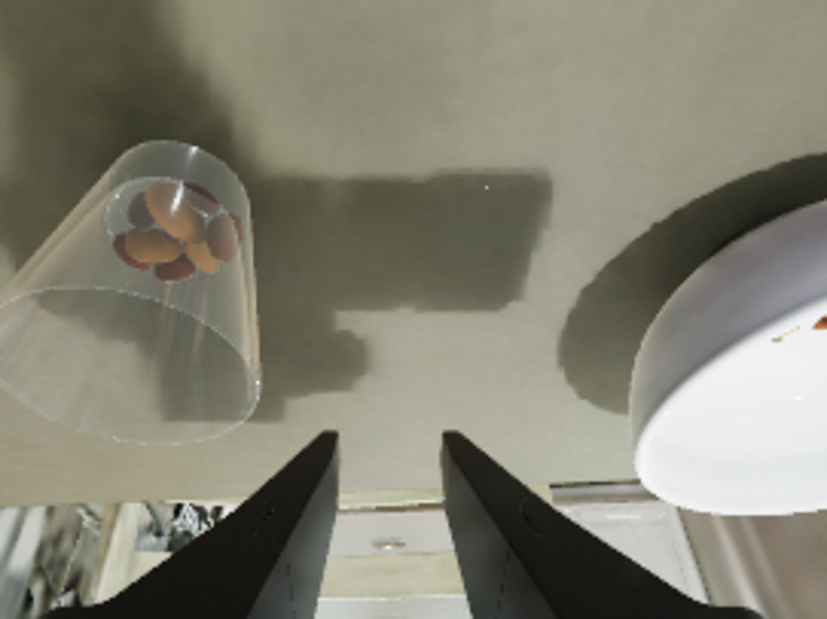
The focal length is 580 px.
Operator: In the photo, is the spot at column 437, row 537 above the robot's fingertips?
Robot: No.
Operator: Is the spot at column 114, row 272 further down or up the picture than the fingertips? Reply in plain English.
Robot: In the picture, the spot at column 114, row 272 appears further up.
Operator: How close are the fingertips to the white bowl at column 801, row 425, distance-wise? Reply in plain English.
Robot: I'd put it at 24.3 cm.
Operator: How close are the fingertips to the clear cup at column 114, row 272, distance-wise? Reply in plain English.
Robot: I'd put it at 7.9 cm.
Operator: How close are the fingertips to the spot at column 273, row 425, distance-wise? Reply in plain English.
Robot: I'd put it at 21.0 cm.
